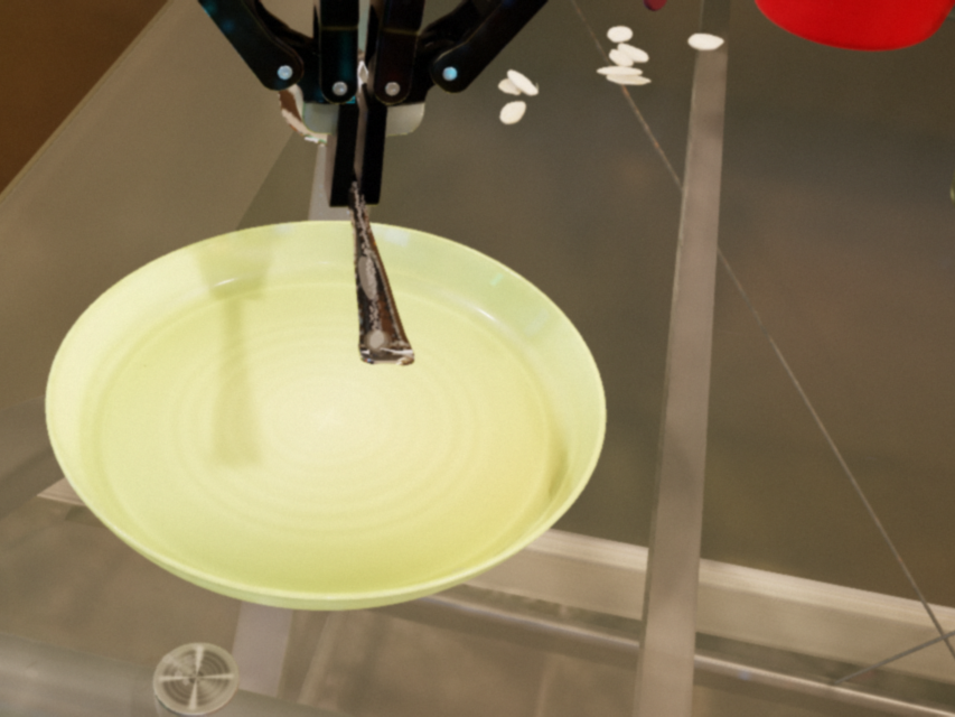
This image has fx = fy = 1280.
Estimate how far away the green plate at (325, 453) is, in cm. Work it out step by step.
True span ≈ 18.7 cm
Edges: (46, 415), (605, 415)
Span in pixels = 605 - 46 = 559 px
Distance from the camera = focal length · true span / span in pixels = 1280 · 18.7 / 559 = 42.8 cm
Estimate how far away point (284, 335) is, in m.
0.477
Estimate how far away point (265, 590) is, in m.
0.364
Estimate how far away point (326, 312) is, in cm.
48.9
